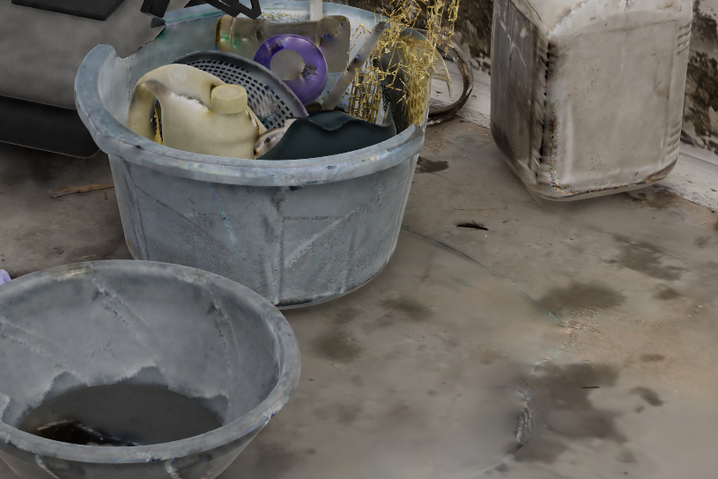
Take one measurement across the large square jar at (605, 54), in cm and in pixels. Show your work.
Actual size ≈ 28.2 cm
Opposite edges: (490, 47), (687, 60)
Apparent size = √((687 − 490)² + (60 − 47)²) = 197 px
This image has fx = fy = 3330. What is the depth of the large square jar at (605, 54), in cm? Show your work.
Depth = focal length × actual size ÷ apparent size = 3330 × 28.2 ÷ 197 = 476.7 cm
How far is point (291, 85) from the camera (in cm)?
453.8
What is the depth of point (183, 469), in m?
3.974
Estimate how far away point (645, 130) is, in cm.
468.2
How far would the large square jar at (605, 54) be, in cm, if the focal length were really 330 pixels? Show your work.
Depth = focal length × actual size ÷ apparent size = 330 × 28.2 ÷ 197 = 47.2 cm
